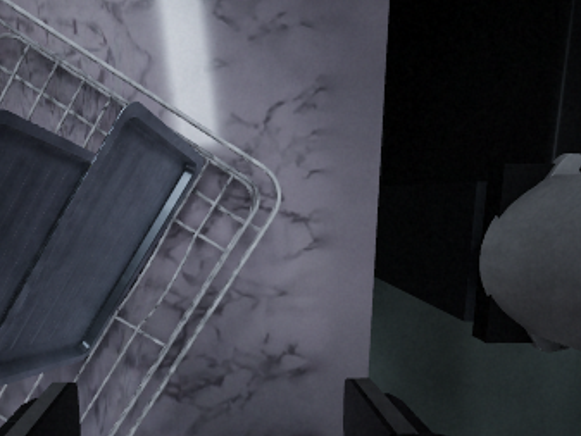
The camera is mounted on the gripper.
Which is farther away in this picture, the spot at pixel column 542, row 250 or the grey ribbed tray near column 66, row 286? the spot at pixel column 542, row 250
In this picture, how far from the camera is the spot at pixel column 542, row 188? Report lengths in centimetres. 45.8 centimetres
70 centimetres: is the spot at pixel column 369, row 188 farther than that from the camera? no
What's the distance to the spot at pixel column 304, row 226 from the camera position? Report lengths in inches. 17.8 inches
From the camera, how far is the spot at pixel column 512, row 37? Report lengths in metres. 0.674 metres
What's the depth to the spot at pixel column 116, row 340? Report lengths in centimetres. 42.3 centimetres
